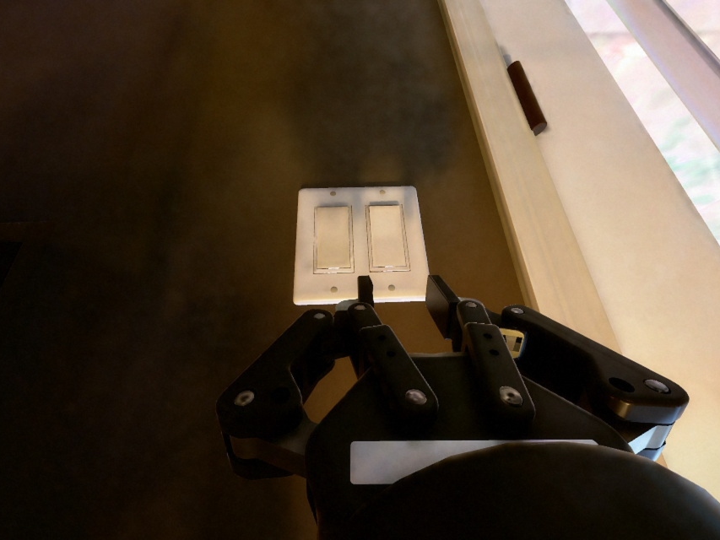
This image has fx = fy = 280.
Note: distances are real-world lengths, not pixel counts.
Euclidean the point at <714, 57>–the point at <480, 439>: 60.7 cm
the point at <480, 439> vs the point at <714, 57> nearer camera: the point at <480, 439>
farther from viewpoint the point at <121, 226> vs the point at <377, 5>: the point at <377, 5>
